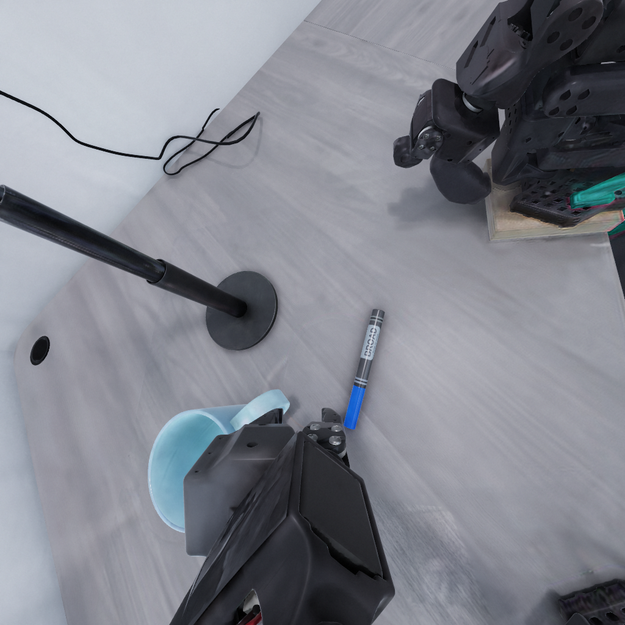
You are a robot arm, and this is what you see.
Straight-line distance, the blue capped marker at (375, 329) to the black stand at (228, 311): 7.5 inches.
Straight-line distance, pixel (125, 55) to pixel (32, 254): 15.1 inches.
Straight-line distance, pixel (387, 44) to pixel (99, 379): 28.9 inches.
Straight-line distance, pixel (354, 179) to pixel (210, 74): 14.4 inches.
The distance between the lens and pixel (99, 379) is 17.4 inches.
Measured from the camera, the farther of the black stand at (228, 311) and the blue capped marker at (375, 329) is the black stand.
